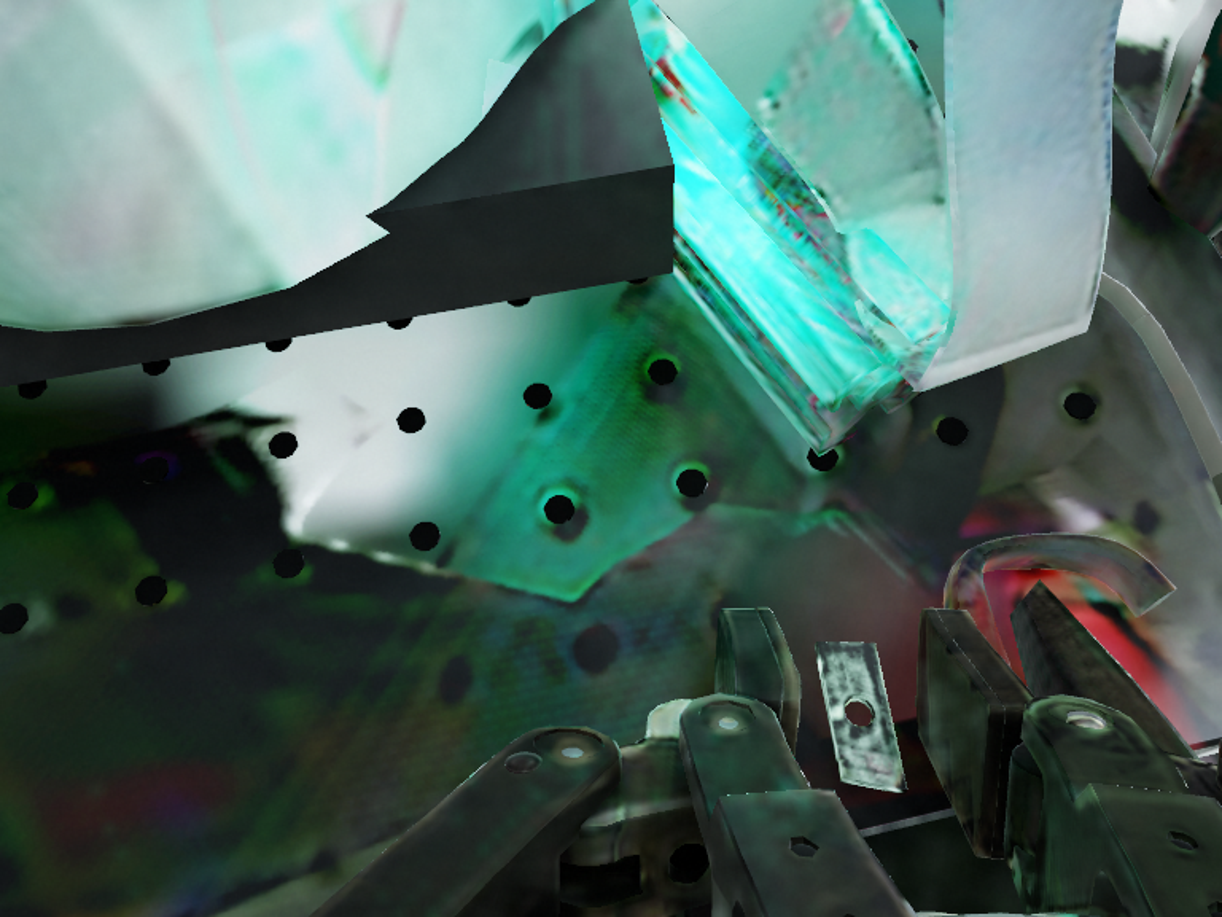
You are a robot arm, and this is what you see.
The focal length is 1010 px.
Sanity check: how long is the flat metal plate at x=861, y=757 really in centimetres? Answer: 2.4 centimeters
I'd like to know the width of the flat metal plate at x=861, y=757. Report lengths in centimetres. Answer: 1.0 centimeters
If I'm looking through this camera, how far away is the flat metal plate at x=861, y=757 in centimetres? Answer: 16.2 centimeters
